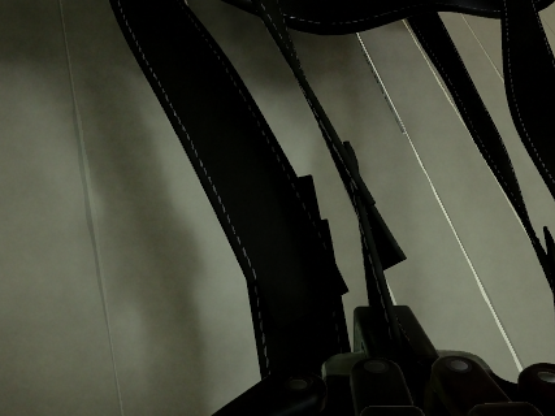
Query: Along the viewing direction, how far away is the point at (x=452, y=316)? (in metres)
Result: Around 0.331 m
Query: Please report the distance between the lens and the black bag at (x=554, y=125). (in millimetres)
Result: Around 251 mm
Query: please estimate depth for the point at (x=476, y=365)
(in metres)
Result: Around 0.119 m
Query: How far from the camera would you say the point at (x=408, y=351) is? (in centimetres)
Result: Around 13.7 cm
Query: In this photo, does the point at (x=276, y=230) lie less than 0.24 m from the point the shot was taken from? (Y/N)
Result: Y
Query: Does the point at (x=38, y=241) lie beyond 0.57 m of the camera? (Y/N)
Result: N
